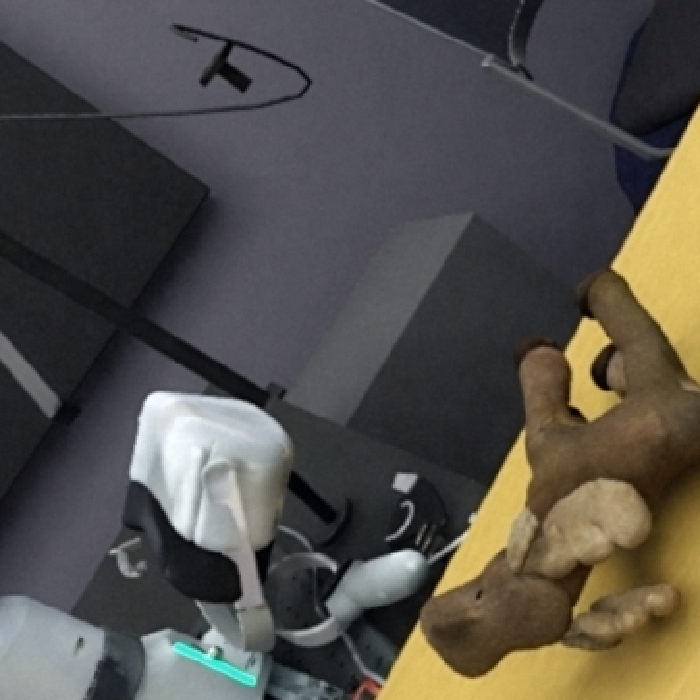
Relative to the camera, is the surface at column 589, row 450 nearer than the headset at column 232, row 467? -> Yes
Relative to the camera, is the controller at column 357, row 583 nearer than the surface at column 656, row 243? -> No
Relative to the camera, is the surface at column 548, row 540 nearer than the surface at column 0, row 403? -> Yes
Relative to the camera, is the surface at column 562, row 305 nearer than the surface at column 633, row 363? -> No
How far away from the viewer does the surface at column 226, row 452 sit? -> Around 74.0 centimetres
